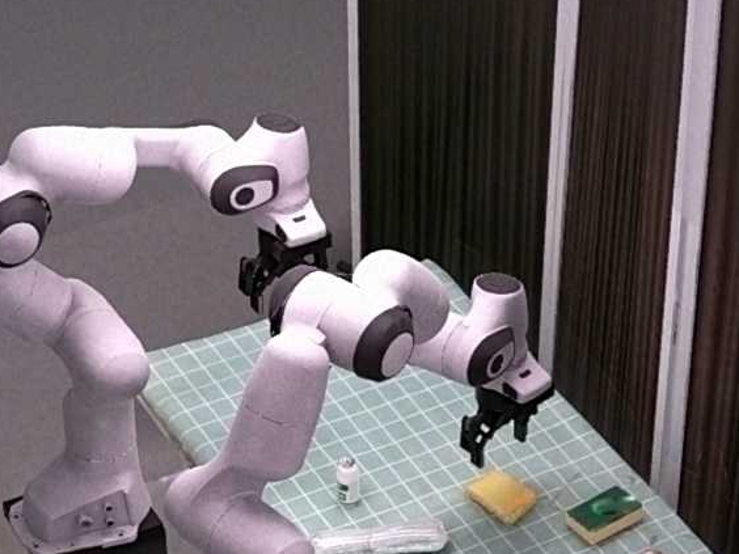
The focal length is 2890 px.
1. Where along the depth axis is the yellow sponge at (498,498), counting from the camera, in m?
around 4.57 metres
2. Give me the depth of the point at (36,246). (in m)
around 4.10 metres
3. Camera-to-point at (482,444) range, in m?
around 4.49 metres
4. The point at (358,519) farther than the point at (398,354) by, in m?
around 0.65 metres
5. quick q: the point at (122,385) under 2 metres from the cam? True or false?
false
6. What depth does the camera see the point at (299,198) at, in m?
around 4.38 metres
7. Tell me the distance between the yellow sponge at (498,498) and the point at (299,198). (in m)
around 0.60 metres
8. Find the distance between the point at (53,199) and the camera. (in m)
around 4.15 metres
